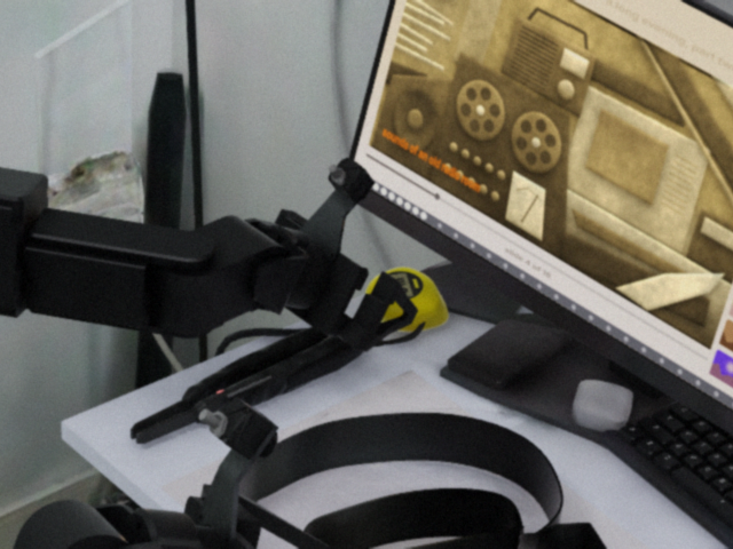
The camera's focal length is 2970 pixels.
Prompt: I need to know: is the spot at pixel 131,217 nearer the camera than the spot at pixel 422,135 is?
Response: No.

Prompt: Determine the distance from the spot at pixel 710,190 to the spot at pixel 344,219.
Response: Approx. 0.32 m.

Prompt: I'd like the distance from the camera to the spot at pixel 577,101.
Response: Approx. 2.40 m.

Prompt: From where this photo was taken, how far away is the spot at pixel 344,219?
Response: Approx. 2.48 m.

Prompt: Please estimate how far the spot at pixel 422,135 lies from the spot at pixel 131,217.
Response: Approx. 0.78 m.

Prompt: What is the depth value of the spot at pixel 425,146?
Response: Approx. 2.52 m.

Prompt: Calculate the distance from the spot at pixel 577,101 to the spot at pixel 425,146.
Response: Approx. 0.17 m.

